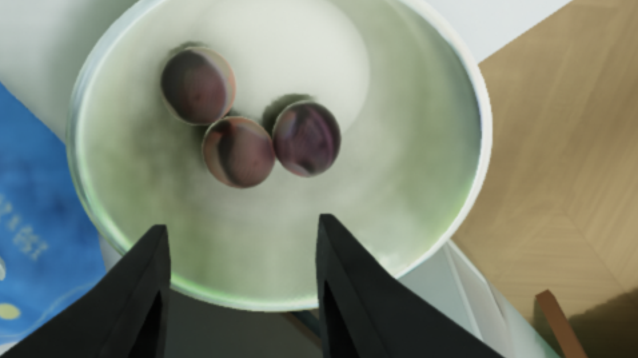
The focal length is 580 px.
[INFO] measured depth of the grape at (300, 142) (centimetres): 19.5
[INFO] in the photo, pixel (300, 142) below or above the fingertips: above
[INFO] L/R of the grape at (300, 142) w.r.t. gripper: right
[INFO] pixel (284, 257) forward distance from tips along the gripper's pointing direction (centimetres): 5.3
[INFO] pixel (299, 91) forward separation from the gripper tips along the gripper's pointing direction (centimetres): 9.0
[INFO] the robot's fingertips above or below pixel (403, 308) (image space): above
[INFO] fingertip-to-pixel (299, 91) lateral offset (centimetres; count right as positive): 2.0
